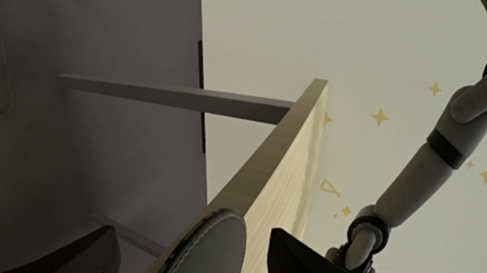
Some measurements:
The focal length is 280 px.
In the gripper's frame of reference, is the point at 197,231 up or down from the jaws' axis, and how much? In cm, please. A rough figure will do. down: 1 cm
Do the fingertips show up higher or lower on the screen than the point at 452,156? lower
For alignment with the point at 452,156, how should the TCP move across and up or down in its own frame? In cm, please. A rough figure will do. right: 30 cm / down: 6 cm
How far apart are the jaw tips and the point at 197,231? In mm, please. approx. 22 mm
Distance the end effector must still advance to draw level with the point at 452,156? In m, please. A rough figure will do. approx. 0.16 m
